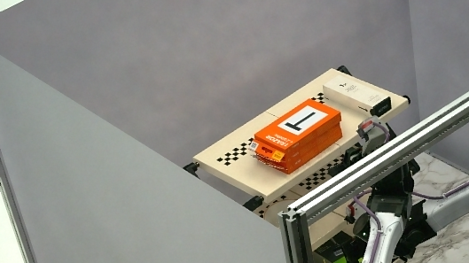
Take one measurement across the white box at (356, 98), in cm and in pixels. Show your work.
Physical size ~ 6.4 cm
Endpoints: (352, 109), (362, 85)
Apparent size = sqrt((362 - 352)**2 + (109 - 85)**2) = 26 px
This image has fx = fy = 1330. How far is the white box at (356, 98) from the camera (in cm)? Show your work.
Distance = focal length * physical size / apparent size = 1330 * 6.4 / 26 = 327.4 cm
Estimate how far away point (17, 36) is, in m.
2.731
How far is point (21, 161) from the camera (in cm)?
275.1
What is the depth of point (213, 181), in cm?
328.6
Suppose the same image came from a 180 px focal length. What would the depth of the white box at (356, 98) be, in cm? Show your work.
Distance = focal length * physical size / apparent size = 180 * 6.4 / 26 = 44.3 cm
